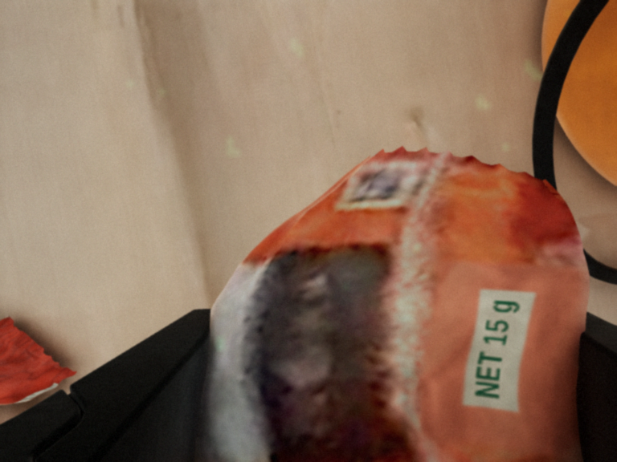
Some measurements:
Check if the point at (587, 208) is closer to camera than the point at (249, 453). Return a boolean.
False

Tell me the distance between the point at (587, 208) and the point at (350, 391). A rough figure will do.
0.22 meters

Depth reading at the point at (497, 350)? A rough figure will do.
0.09 meters

